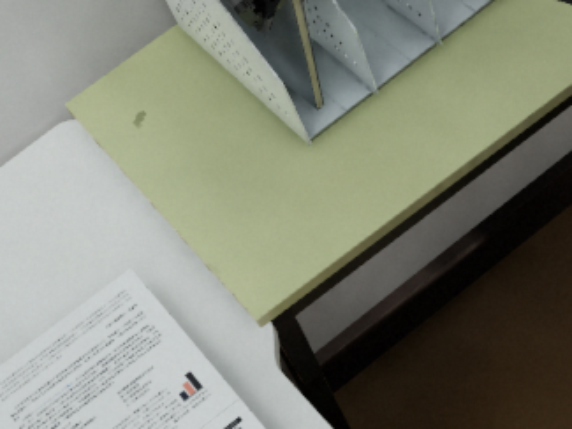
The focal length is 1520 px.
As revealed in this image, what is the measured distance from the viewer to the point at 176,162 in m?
1.505

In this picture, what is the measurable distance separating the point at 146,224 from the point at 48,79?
21.4 cm

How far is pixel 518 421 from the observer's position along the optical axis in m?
2.041

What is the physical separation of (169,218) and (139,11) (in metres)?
0.266

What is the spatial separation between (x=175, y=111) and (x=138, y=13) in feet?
0.423

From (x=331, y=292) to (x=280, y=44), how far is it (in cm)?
65.5

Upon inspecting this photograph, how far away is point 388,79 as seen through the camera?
1482 mm

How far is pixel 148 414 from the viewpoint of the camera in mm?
1283

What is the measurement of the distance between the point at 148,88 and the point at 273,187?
217 mm

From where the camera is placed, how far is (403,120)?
1449mm

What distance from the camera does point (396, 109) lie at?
146.0 cm

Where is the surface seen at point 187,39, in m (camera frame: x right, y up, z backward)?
(-0.105, 0.186, -1.611)

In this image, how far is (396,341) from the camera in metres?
2.170

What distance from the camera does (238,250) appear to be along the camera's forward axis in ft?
4.631

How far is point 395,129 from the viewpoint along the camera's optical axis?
144.6cm

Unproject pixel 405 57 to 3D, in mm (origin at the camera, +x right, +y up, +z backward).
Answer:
(116, 154, -1489)

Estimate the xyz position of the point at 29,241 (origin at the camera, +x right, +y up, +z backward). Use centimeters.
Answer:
(-25.9, -2.8, -152.2)
